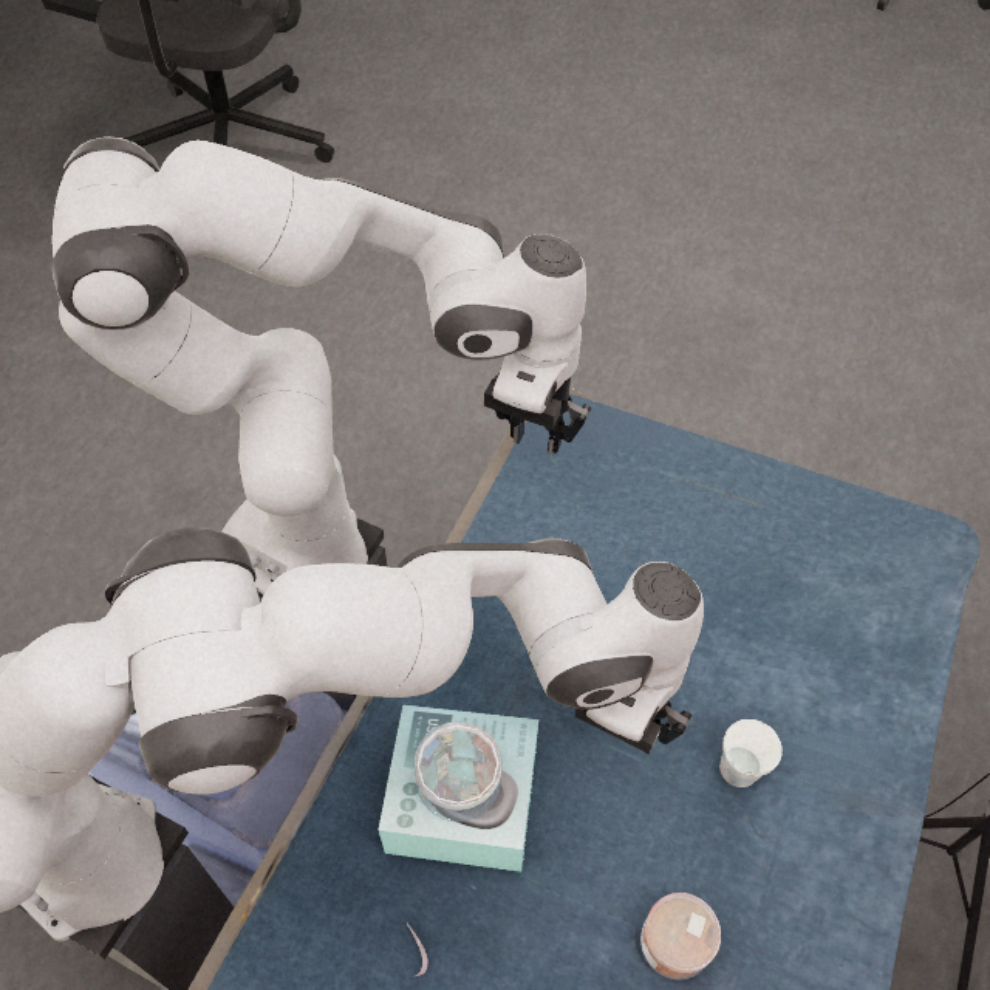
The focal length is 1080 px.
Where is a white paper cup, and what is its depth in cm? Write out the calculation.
Position in the image: (752, 761)
Opposite edges: (750, 719), (750, 785)
Apparent span = 785 − 719 = 66 px
Actual span ≈ 8.6 cm
Distance from the camera = focal length × actual span ÷ apparent span = 1080 × 8.6 ÷ 66 = 140.7 cm
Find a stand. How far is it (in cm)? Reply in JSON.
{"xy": [984, 825], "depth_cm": 182.4}
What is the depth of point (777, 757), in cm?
136.3
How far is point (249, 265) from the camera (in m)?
1.06
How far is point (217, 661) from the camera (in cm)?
83.2
